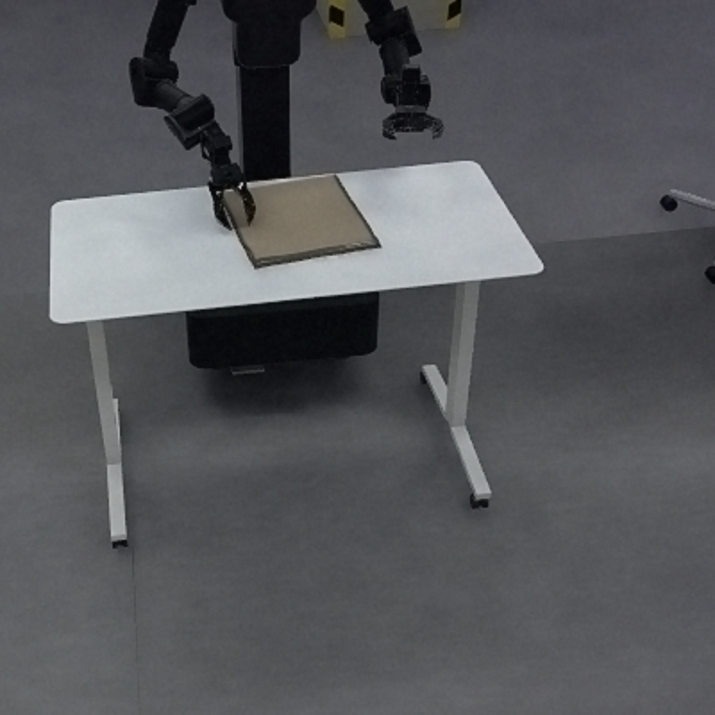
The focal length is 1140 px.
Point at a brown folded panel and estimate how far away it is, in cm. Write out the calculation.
Position in the image: (283, 231)
Opposite edges: (235, 231), (358, 209)
Size in the image = √((358 − 235)² + (231 − 209)²) = 125 px
Real size ≈ 33.5 cm
Depth = focal length × real size / size in the image = 1140 × 33.5 / 125 = 305.5 cm
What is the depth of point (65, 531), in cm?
322.7
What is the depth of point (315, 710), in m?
2.72
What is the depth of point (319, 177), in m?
3.15
